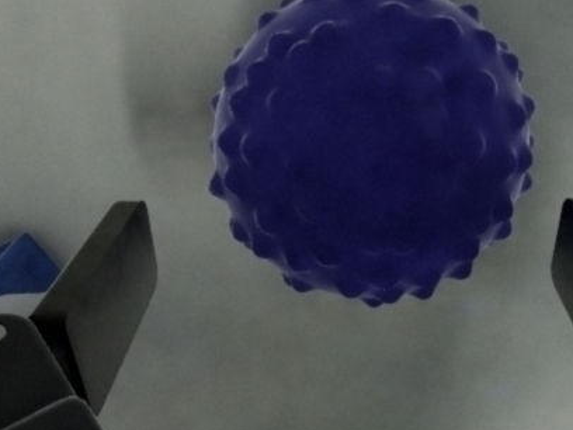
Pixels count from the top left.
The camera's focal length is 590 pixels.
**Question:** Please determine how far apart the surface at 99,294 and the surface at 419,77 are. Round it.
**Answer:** 7 centimeters.

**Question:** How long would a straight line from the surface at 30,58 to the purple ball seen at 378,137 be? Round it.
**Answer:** 14 centimeters.

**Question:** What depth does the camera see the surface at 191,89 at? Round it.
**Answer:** 20 centimeters.

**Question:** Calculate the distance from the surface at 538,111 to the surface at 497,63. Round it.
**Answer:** 7 centimeters.

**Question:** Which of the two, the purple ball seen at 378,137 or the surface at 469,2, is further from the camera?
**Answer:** The surface at 469,2.

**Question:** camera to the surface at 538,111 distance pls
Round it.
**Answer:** 19 centimeters.

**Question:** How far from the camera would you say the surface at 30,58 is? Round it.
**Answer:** 20 centimeters.

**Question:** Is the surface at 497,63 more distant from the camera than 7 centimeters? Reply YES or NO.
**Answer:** YES.

